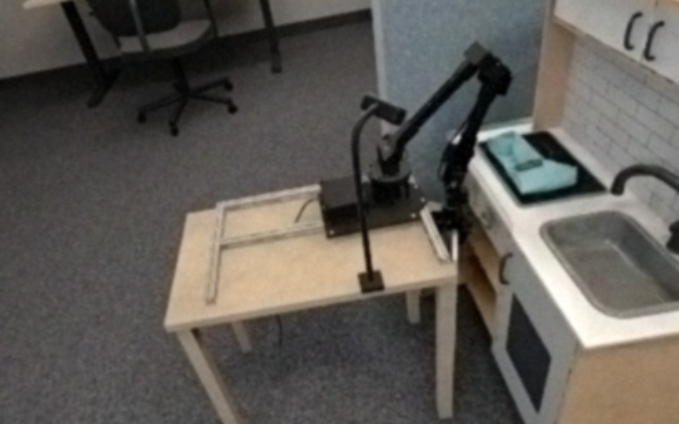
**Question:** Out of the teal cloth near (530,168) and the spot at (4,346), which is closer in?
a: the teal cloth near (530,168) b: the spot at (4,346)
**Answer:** a: the teal cloth near (530,168)

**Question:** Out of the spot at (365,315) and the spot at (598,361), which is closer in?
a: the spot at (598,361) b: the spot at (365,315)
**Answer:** a: the spot at (598,361)

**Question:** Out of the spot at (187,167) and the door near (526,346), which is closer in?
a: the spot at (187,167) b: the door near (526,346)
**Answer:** b: the door near (526,346)

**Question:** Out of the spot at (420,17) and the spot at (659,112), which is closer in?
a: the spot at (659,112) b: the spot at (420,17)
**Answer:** a: the spot at (659,112)

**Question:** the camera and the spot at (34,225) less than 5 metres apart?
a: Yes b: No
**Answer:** a: Yes

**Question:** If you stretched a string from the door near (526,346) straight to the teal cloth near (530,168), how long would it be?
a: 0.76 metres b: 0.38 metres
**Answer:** b: 0.38 metres

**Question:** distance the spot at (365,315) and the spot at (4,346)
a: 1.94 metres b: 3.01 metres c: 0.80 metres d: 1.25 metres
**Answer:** d: 1.25 metres

